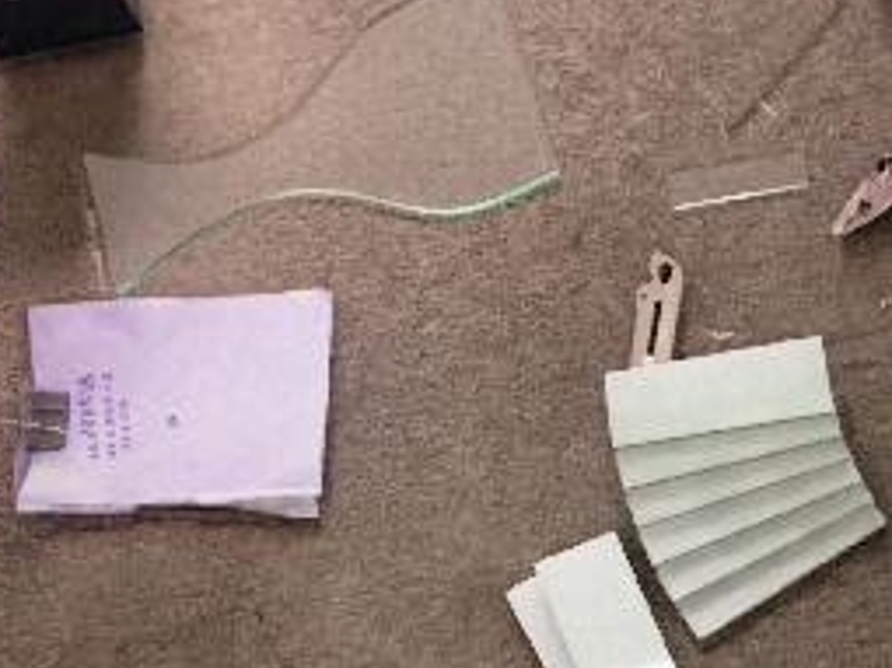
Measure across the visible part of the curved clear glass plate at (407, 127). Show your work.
Actual size ~ 37.0 cm
Edges: (98, 218), (527, 75)
Size in the image = sqrt((527 - 98)**2 + (218 - 75)**2) = 452 px
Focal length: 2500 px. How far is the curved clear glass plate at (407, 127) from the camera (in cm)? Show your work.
Depth = focal length * actual size / size in the image = 2500 * 37.0 / 452 = 204.6 cm
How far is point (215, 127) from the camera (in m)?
2.08
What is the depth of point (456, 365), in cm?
190.5
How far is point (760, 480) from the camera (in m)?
1.76
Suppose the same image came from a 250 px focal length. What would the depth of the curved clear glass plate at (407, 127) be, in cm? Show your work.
Depth = focal length * actual size / size in the image = 250 * 37.0 / 452 = 20.5 cm
